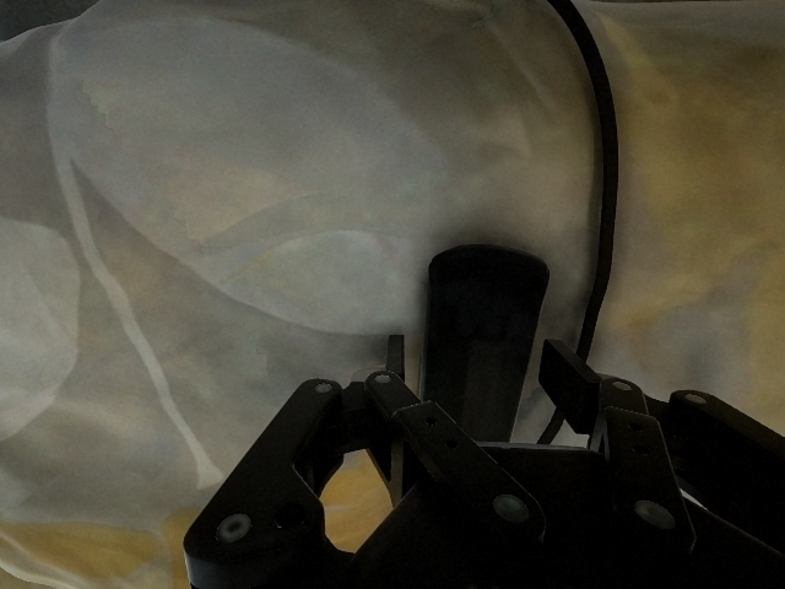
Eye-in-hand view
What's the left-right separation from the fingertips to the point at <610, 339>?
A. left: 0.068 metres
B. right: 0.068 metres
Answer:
B
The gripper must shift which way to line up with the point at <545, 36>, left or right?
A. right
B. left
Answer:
A
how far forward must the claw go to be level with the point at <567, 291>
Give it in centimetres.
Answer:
0.8 centimetres
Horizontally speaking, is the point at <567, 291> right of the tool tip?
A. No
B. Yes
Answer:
B
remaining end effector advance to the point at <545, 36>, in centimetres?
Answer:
1.7 centimetres
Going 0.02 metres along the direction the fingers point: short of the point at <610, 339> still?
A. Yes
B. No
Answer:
B
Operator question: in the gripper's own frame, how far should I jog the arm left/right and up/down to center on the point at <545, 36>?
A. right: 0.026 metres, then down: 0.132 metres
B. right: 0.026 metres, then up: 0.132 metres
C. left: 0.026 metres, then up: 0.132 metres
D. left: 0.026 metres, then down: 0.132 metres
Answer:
B
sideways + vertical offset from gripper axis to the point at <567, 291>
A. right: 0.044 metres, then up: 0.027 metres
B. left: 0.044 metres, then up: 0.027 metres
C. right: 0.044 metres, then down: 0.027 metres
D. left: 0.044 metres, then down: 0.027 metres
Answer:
A
